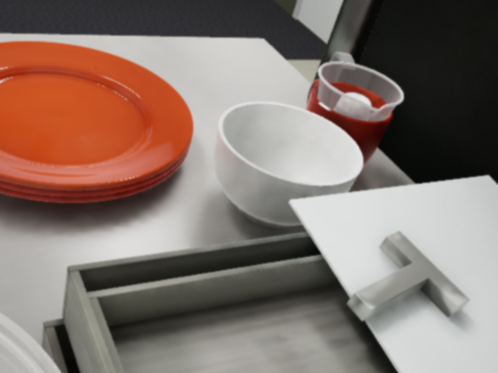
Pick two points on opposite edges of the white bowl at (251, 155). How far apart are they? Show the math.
Real span: about 11.7 cm
Edge pixels: (215, 144), (349, 189)
Apparent span = sqrt((349 - 215)^2 + (189 - 144)^2) = 141 px
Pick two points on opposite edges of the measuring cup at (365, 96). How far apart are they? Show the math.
Real span: about 8.2 cm
Edge pixels: (318, 68), (391, 112)
Apparent span = sqrt((391 - 318)^2 + (112 - 68)^2) = 85 px
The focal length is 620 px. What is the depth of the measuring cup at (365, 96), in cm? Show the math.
Distance = focal length * real span / apparent span = 620 * 8.2 / 85 = 59.8 cm
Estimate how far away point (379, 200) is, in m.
0.46
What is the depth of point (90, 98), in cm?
63.3
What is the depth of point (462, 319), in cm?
39.1
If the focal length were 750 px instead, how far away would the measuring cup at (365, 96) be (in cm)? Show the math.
Distance = focal length * real span / apparent span = 750 * 8.2 / 85 = 72.4 cm
